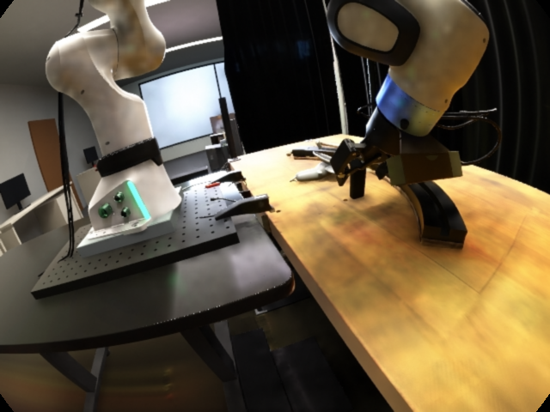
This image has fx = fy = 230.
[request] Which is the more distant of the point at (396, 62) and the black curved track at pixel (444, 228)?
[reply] The black curved track at pixel (444, 228).
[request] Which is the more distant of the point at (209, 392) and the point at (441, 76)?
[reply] The point at (209, 392).
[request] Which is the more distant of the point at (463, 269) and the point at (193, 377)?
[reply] The point at (193, 377).
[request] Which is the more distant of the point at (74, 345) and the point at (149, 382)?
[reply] The point at (149, 382).
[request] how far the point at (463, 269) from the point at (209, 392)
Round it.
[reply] 0.98 m.
